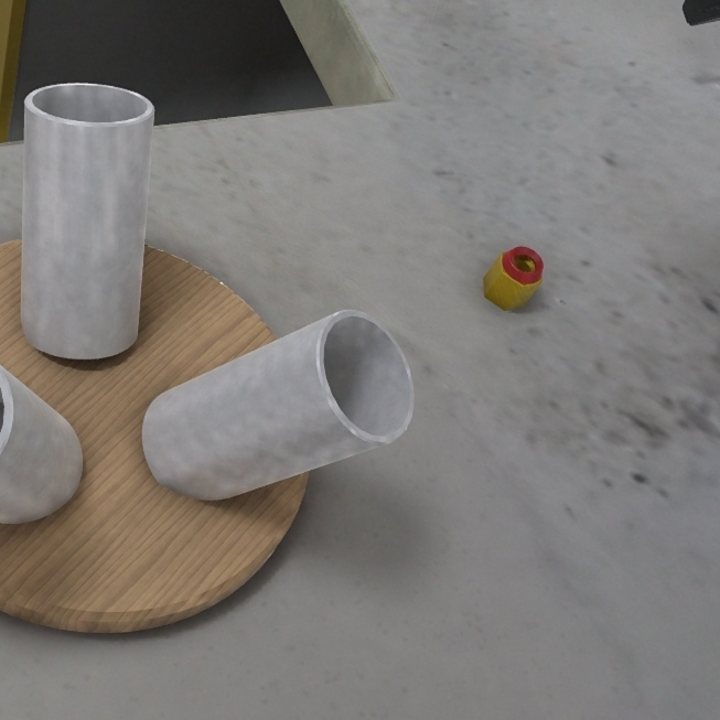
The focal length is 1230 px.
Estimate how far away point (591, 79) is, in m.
0.73
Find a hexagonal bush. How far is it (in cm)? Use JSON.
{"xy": [509, 289], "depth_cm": 61.1}
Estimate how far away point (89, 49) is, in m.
1.56
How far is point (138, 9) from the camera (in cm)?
152.6
